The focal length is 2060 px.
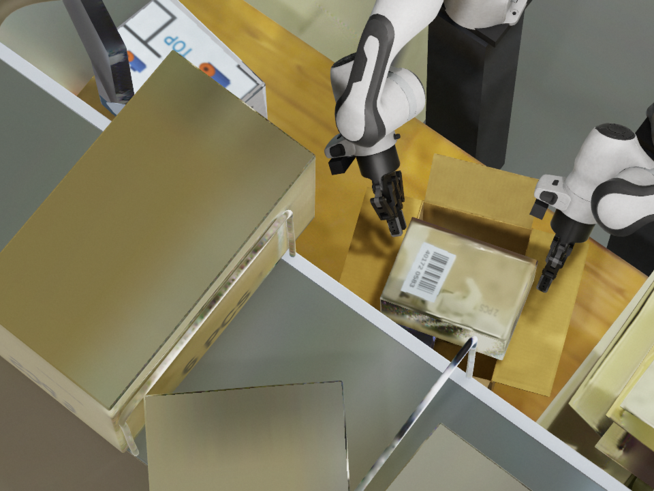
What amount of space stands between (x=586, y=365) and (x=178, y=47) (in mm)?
994

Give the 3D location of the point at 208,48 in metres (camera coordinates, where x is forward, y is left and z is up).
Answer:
(3.988, 0.230, 0.380)

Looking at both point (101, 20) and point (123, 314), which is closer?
point (123, 314)

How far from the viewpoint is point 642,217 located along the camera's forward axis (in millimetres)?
3493

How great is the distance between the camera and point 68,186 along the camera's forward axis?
318.5 centimetres

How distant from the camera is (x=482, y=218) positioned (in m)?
3.905

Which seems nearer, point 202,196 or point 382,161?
point 202,196

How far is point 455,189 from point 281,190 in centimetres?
77.5

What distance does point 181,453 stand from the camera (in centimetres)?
307.6

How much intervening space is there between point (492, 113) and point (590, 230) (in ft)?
2.910

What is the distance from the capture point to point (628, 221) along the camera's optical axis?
3.501 meters

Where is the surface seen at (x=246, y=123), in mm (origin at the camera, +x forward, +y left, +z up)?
(3209, 125, 191)

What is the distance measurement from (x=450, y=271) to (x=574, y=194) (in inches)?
10.80

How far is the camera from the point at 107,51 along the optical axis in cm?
354.4

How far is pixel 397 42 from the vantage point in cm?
348.6

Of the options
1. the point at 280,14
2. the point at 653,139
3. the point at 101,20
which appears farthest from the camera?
the point at 280,14

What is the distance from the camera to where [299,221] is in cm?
337.2
